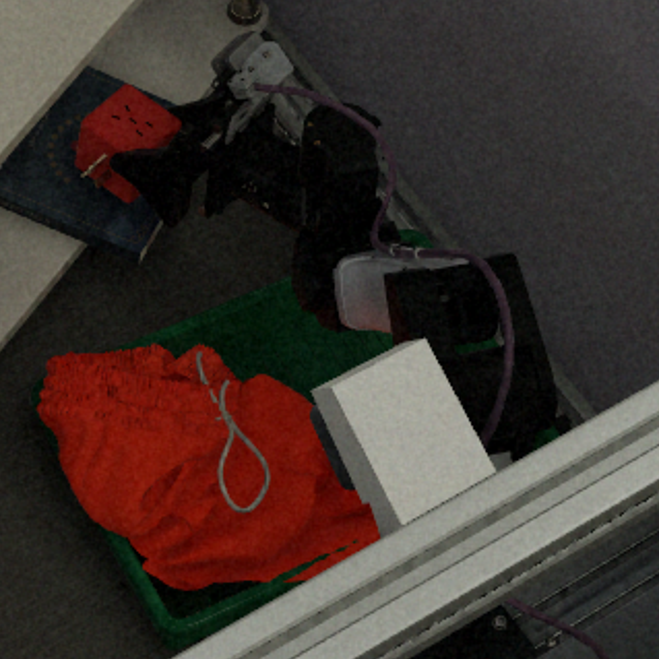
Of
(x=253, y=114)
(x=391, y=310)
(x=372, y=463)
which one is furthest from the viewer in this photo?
(x=253, y=114)

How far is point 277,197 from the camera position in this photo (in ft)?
7.267

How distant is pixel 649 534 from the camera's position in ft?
7.780

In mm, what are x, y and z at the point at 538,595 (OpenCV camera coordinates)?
(168, 214, 2327)

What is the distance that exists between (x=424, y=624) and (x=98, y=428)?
1059mm

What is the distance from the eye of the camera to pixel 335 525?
2.299 metres

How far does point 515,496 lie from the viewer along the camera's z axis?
1222 millimetres

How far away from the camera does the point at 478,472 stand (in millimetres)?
1227

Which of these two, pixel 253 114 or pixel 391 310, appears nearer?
pixel 391 310

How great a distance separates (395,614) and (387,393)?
10.1cm

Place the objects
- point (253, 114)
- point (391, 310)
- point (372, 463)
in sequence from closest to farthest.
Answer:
point (372, 463), point (391, 310), point (253, 114)

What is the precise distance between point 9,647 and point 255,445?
253mm

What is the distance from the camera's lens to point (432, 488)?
121.9cm

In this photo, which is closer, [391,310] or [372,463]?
[372,463]

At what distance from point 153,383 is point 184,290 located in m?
0.206

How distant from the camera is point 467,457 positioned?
1.228 meters

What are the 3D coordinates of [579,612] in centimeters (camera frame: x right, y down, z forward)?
(20.1, 22.7, 232.4)

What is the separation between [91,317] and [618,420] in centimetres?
120.7

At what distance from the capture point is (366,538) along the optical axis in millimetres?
2261

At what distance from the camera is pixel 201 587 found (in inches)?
88.52

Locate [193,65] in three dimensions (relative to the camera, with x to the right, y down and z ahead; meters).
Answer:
(-0.119, -0.230, 2.479)

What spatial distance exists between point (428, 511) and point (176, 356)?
116.3 cm
